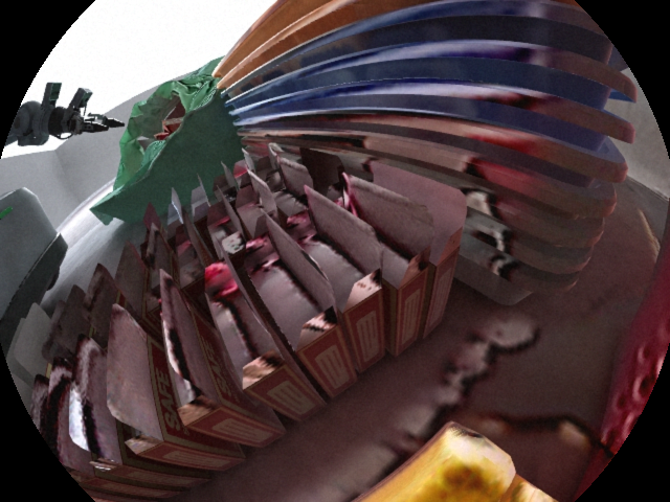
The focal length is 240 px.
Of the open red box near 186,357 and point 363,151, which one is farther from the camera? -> Point 363,151.
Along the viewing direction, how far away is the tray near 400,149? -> 10.7 cm.
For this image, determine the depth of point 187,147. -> 28.9 cm.
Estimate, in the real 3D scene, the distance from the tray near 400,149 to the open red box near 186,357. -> 12.4 cm.
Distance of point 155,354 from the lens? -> 8.8 cm.
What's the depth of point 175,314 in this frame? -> 7.4 cm.
